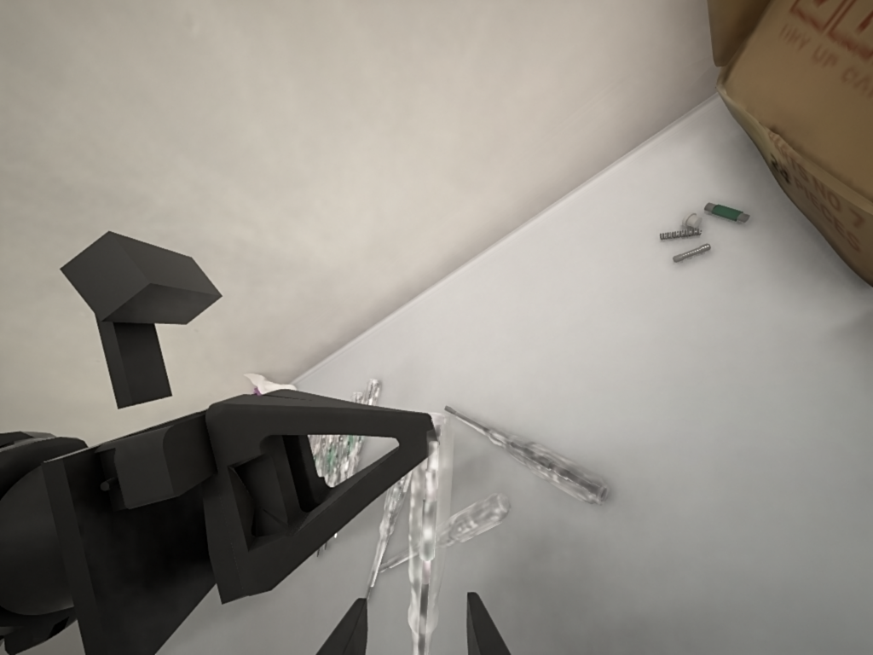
Could you work out how far sideways the hand must move to line up with the clear screwdriver located at (463, 520)?
right by 2.5 cm
Side offset from my fingertips to point (829, 213)?
right by 18.3 cm
What's the camera depth reading for the screwdriver tester located at (422, 582)?
13.4 cm
For a straight-on approach to point (105, 332), what lateral and vertical repositioning does the gripper need first?
left by 12.2 cm and up by 8.4 cm
What vertical correction in the tool frame aligns the tool tip with point (141, 431)?
up by 5.3 cm
Figure out whether point (141, 431) lies left or right of the hand.
left
How far into the scene is point (829, 213), counting from the camera?
15.3 cm
Estimate how much forward motion is left before the fingertips draw even with the clear screwdriver located at (463, 520).
12.8 cm
